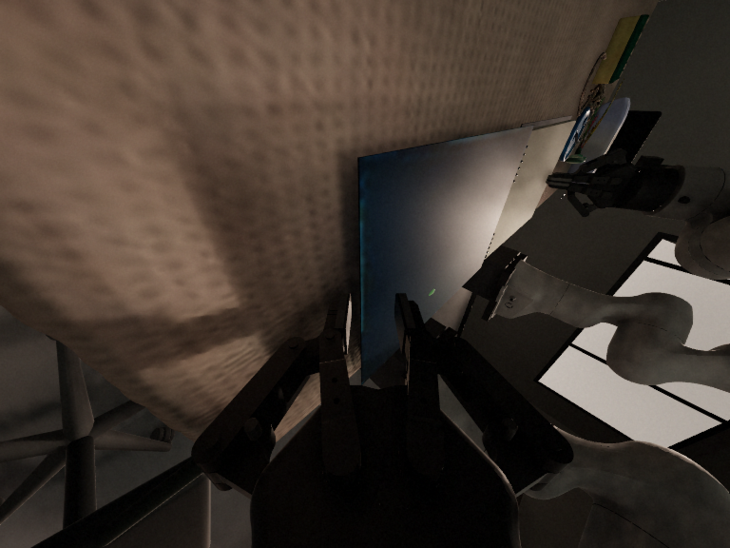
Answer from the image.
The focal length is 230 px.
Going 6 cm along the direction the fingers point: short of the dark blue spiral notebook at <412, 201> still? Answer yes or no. no
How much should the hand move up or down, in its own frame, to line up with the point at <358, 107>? 11.8 cm up
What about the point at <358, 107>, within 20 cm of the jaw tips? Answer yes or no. yes
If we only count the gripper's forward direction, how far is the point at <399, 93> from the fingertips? 4.6 cm
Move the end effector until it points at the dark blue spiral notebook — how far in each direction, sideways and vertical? 2.6 cm to the right; 6.7 cm up
